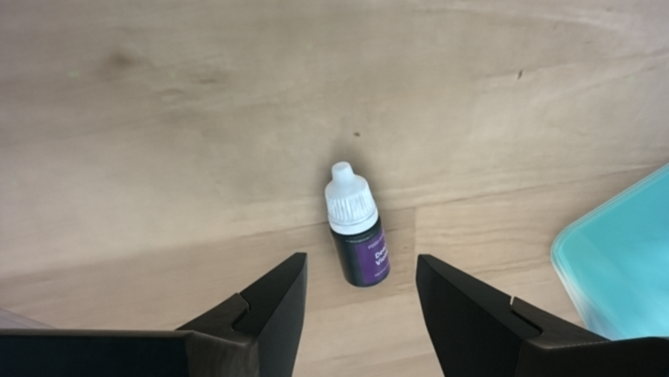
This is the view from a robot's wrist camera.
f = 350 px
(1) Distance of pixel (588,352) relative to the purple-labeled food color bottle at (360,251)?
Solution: approximately 7.7 cm
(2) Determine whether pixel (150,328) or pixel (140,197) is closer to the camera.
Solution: pixel (140,197)
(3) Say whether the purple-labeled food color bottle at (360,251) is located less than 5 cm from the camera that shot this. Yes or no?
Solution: no
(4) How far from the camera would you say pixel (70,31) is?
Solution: approximately 9.1 cm
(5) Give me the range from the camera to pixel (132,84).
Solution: approximately 9.9 cm
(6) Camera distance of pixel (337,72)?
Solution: approximately 10.7 cm
